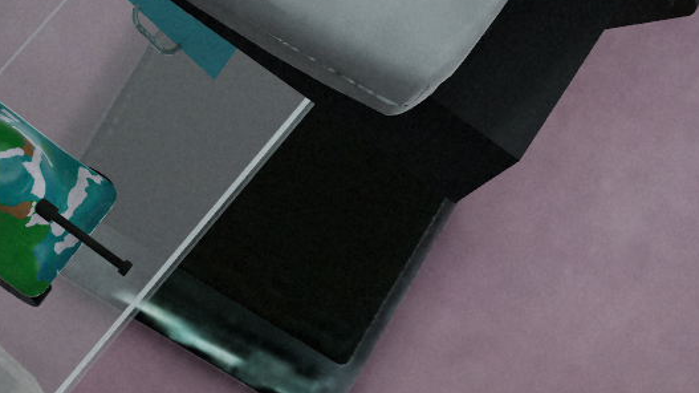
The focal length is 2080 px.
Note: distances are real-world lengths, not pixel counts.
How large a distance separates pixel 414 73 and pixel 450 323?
0.435 metres

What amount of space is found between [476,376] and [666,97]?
4.17 inches

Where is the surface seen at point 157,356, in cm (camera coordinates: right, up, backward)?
(-5.8, -4.8, -62.5)

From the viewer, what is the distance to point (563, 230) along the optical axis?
25.52 inches

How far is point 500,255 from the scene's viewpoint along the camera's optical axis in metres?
0.644

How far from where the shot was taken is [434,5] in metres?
0.207

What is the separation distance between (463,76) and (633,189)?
0.427m

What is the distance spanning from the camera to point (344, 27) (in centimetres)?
20.8

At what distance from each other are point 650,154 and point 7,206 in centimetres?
26.4

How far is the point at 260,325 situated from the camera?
2.036 feet

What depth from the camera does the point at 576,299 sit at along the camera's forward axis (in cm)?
64.8

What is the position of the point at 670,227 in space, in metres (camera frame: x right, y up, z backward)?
(0.100, -0.010, -0.654)

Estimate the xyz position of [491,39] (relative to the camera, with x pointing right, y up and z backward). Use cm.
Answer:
(1.6, 1.8, -23.4)

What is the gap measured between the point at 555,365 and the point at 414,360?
4.4 cm

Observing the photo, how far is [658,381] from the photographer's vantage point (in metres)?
0.651

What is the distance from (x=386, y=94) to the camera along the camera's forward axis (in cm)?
21.4

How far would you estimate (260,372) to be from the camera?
62.0 cm
